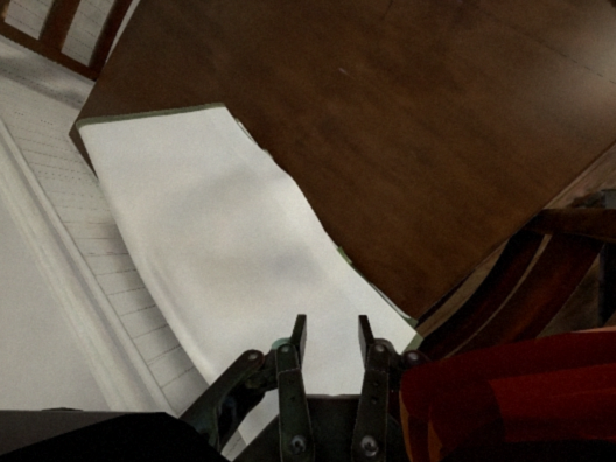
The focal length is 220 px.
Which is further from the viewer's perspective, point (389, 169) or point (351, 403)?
point (389, 169)

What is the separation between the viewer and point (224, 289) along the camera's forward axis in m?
0.310

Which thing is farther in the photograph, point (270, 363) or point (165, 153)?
point (165, 153)

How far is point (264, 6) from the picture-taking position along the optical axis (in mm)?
466

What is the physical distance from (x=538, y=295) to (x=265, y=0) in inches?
27.86

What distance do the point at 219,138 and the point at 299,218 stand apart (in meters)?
0.211

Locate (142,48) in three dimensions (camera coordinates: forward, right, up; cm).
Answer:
(60.8, -41.1, 46.3)

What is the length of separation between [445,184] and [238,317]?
1.176 ft

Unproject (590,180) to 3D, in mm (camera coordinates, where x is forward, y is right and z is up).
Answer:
(761, 1128, 202)

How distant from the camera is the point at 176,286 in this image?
0.307m

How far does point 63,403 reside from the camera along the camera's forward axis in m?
0.328

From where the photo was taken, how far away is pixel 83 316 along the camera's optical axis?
0.400m

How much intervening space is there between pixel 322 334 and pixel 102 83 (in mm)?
876

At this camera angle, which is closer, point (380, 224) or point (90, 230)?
point (380, 224)

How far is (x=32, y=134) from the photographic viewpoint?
662 mm

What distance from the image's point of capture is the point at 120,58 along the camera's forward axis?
642 millimetres

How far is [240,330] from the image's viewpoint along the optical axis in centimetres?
29.4
